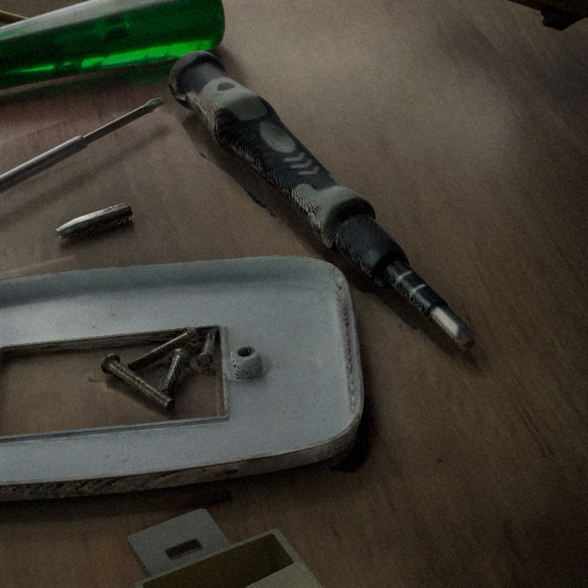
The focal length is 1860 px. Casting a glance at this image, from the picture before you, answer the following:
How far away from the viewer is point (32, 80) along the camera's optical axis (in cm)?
61.6

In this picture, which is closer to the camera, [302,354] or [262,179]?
[302,354]

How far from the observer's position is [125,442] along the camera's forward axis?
18.12 inches

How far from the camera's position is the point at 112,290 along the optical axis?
0.52 meters

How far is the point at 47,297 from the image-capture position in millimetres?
516

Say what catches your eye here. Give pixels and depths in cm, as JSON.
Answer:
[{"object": "screw", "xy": [122, 372], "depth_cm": 48.2}, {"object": "white wall plate", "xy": [318, 376], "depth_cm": 47.6}]

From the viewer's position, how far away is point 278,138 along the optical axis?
1.798 feet

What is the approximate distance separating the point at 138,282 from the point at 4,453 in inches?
2.99

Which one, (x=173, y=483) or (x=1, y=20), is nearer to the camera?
(x=173, y=483)

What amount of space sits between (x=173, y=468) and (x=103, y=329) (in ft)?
0.24

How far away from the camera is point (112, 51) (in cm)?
61.6

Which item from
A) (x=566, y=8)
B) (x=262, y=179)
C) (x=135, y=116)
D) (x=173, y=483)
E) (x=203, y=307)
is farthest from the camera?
(x=135, y=116)

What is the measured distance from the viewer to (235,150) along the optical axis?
0.56 m

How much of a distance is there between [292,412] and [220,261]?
0.07 metres

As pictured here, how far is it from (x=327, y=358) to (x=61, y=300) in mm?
81

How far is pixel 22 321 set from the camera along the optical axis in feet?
1.67

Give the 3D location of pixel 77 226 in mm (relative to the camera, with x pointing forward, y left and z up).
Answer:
(543, 63, 20)

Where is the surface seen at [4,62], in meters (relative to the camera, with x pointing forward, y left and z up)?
(0.608, 0.095, 0.076)
